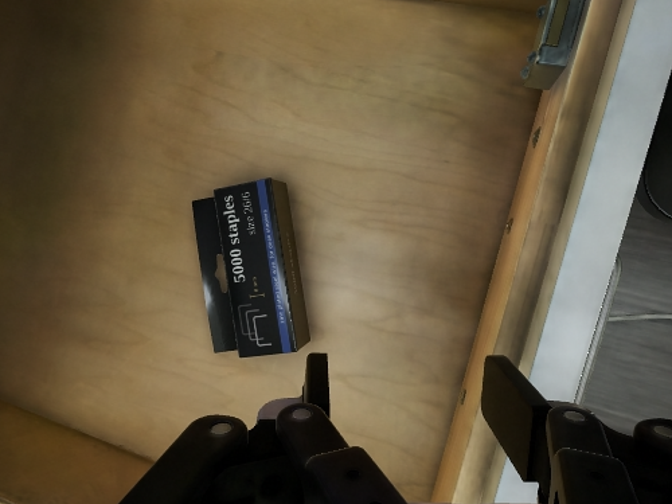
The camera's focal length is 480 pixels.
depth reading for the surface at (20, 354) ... 38 cm
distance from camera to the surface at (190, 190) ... 34 cm
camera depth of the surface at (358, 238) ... 31 cm
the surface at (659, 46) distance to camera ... 18 cm
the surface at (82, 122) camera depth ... 36 cm
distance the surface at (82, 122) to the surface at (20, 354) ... 19 cm
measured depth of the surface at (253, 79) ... 33 cm
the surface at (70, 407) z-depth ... 37 cm
